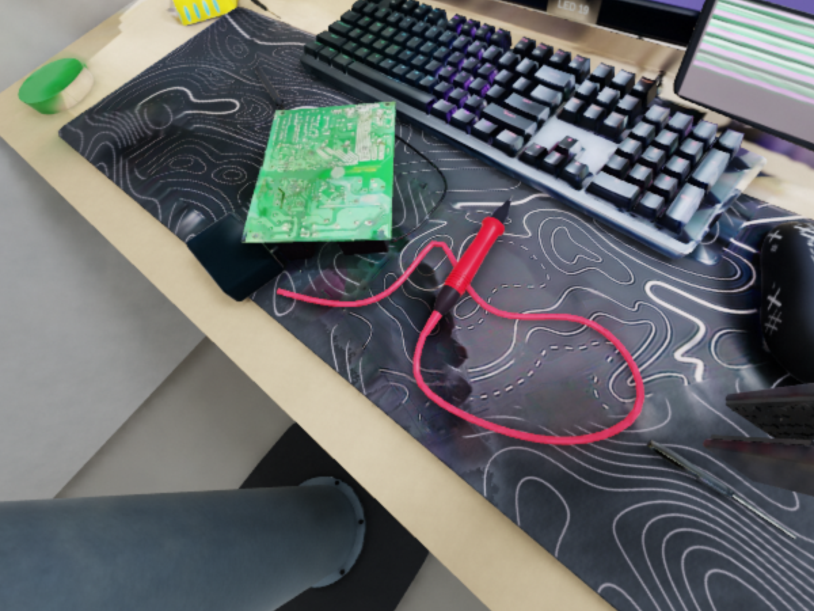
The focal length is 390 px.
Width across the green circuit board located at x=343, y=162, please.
4.4 inches
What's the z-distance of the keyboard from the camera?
15.1 inches
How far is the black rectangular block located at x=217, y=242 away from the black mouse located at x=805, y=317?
16.4 inches
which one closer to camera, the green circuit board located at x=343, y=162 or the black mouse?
The black mouse
